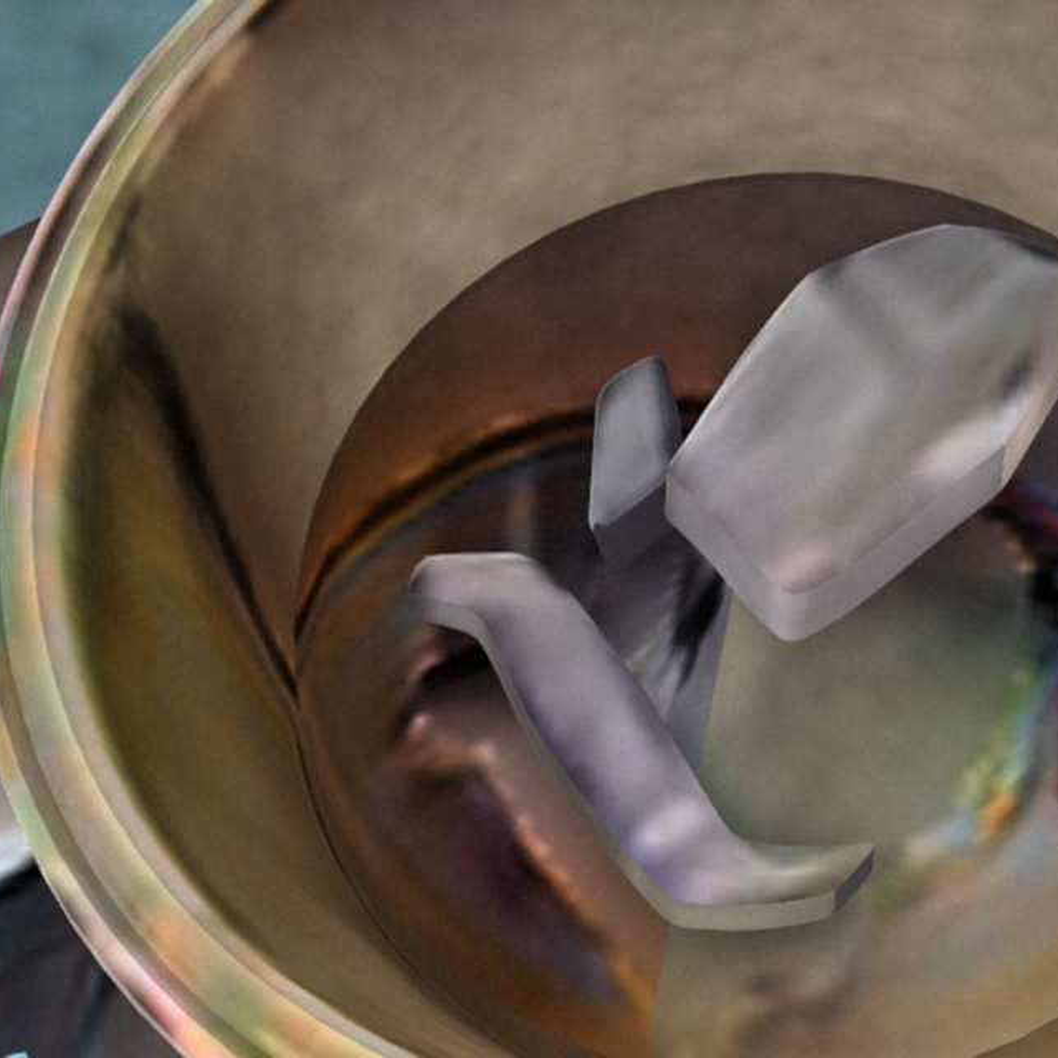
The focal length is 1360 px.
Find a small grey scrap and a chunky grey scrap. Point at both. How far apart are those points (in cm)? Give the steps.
Small grey scrap: pixel (648, 400), depth ~ 17.1 cm
Chunky grey scrap: pixel (886, 369), depth ~ 14.9 cm
Gap across the image ~ 2.3 cm
Depth gap = 17.1 - 14.9 = 2.2 cm
Total distance = sqrt(gap across the image**2 + depth gap**2) = sqrt(2.3**2 + 2.2**2) = 3.2 cm
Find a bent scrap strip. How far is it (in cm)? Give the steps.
Pixel: (642, 769)
Edges: (411, 578), (816, 920)
Size in pixels = sqrt((816 - 411)**2 + (920 - 578)**2) = 530 px
Real size ~ 6.2 cm
Depth = focal length * real size / size in pixels = 1360 * 6.2 / 530 = 15.9 cm
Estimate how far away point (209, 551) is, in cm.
18.0
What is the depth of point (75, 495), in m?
0.147
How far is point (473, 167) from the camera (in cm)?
20.4
